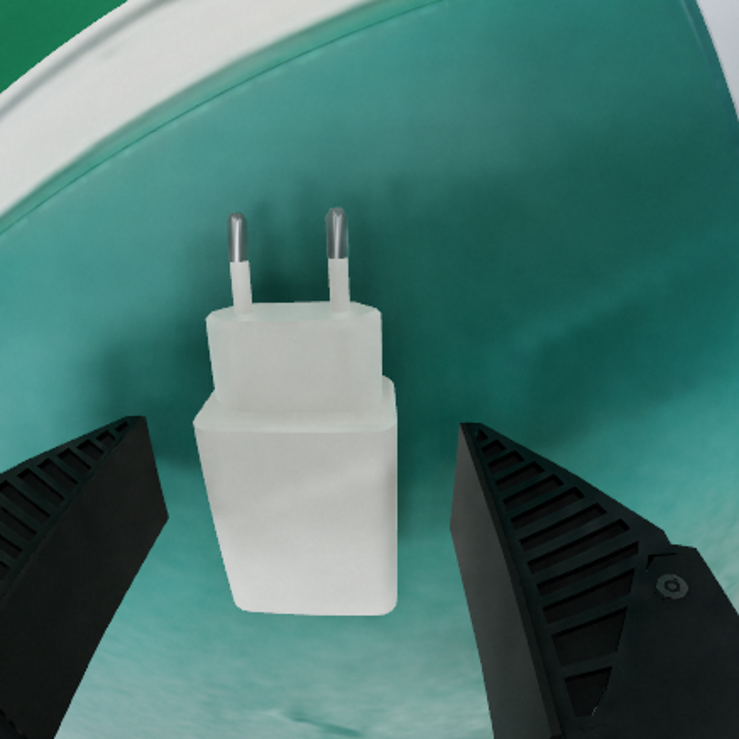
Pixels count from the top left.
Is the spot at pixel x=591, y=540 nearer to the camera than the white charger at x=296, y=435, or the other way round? the spot at pixel x=591, y=540
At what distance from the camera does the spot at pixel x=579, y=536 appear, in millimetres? about 66 millimetres
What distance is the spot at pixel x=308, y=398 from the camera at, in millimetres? about 93 millimetres
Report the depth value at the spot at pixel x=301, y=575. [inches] about 4.1 inches
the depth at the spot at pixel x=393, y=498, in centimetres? about 9.7 centimetres
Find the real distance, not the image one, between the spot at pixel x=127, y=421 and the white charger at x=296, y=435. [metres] about 0.037 metres
